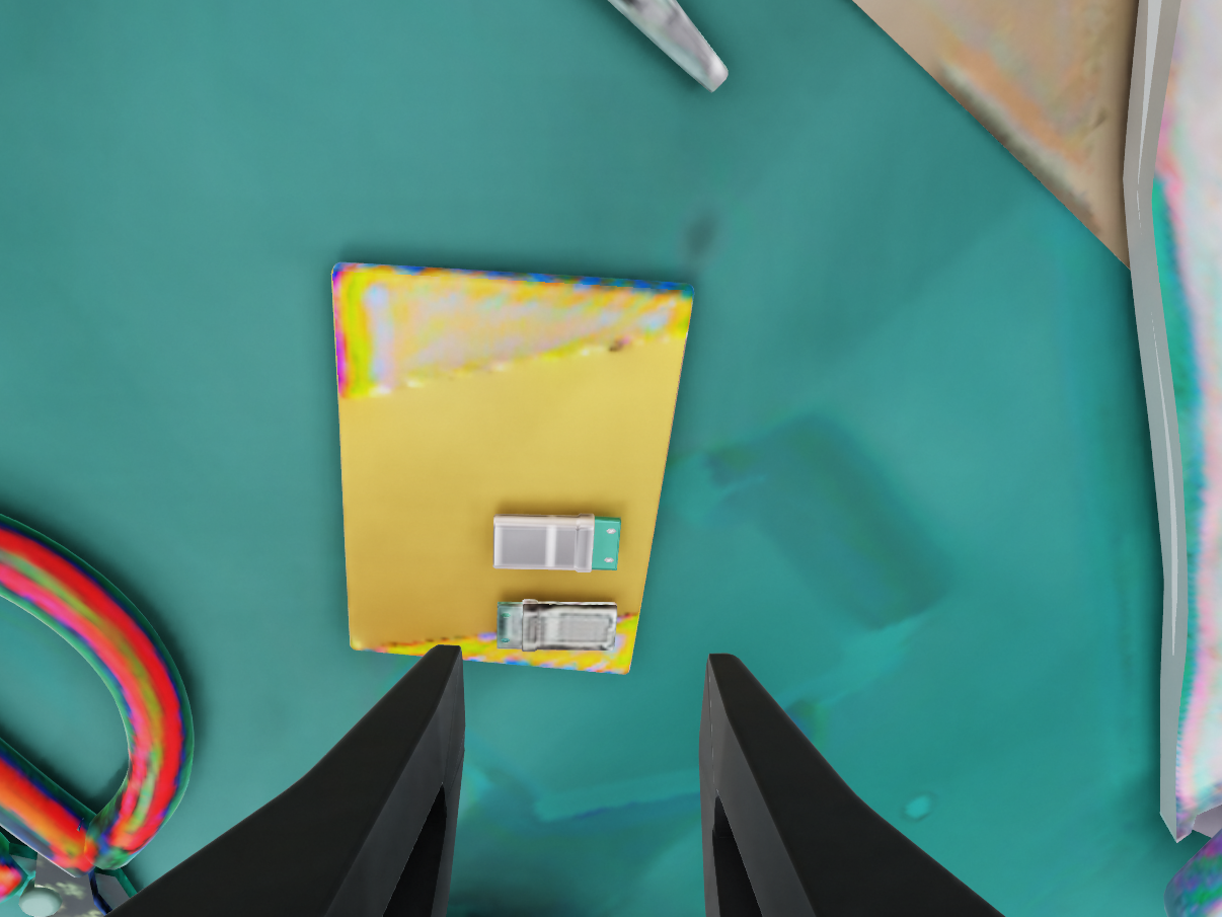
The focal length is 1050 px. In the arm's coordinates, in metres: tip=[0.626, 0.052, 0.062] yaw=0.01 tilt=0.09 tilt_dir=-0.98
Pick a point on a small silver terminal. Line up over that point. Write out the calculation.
Small silver terminal: at (571, 547)
Spot straight below the gripper: (578, 545)
Error right in the picture ≈ -0.001 m
Error up in the picture ≈ -0.001 m
Picture right, in the arm's axes = (cos(yaw), sin(yaw)) = (cos(0.01), sin(0.01)) = (1.000, 0.010)
Picture up, in the arm's axes = (-sin(yaw), cos(yaw)) = (-0.010, 1.000)
Move = error right × picture right + error up × picture up = -0.001 × (1.000, 0.010) + (-0.001) × (-0.010, 1.000) = (-0.001, -0.001) m
Target = tip + move = (0.626, 0.052) + (-0.001, -0.001) = (0.625, 0.051) m
Length of the move = √((-0.001)² + (-0.001)²) = 0.001 m
Lined up already (within 0.02 m)? 0.001 < 0.02, so yes
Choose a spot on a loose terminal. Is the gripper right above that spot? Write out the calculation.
Loose terminal: at (533, 623)
Spot straight below the gripper: (578, 545)
Error right in the picture ≈ -0.006 m
Error up in the picture ≈ -0.014 m
Picture right, in the arm's axes = (cos(yaw), sin(yaw)) = (cos(0.01), sin(0.01)) = (1.000, 0.010)
Picture up, in the arm's axes = (-sin(yaw), cos(yaw)) = (-0.010, 1.000)
Move = error right × picture right + error up × picture up = -0.006 × (1.000, 0.010) + (-0.014) × (-0.010, 1.000) = (-0.006, -0.014) m
Target = tip + move = (0.626, 0.052) + (-0.006, -0.014) = (0.620, 0.038) m
Length of the move = √((-0.006)² + (-0.014)²) = 0.015 m
Lined up (within 0.02 m)? 0.015 < 0.02, so yes
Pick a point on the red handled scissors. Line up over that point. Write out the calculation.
Red handled scissors: at (143, 669)
Spot straight below the gripper: (578, 545)
Error right in the picture ≈ -0.060 m
Error up in the picture ≈ -0.020 m
Picture right, in the arm's axes = (cos(yaw), sin(yaw)) = (cos(0.01), sin(0.01)) = (1.000, 0.010)
Picture up, in the arm's axes = (-sin(yaw), cos(yaw)) = (-0.010, 1.000)
Move = error right × picture right + error up × picture up = -0.060 × (1.000, 0.010) + (-0.020) × (-0.010, 1.000) = (-0.060, -0.021) m
Target = tip + move = (0.626, 0.052) + (-0.060, -0.021) = (0.566, 0.031) m
Length of the move = √((-0.060)² + (-0.021)²) = 0.064 m
Lined up already (within 0.02 m)? 0.064 ≥ 0.02, so no
